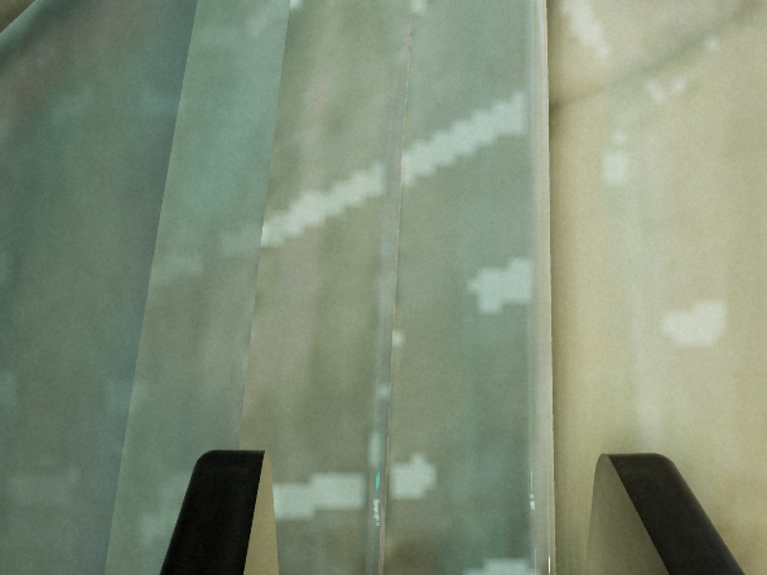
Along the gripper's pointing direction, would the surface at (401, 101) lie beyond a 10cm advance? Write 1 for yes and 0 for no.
0
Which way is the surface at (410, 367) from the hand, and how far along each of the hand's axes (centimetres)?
0.1cm to the left, then 0.6cm up, then 2.6cm forward
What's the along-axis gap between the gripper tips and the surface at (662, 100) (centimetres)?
About 4.8cm
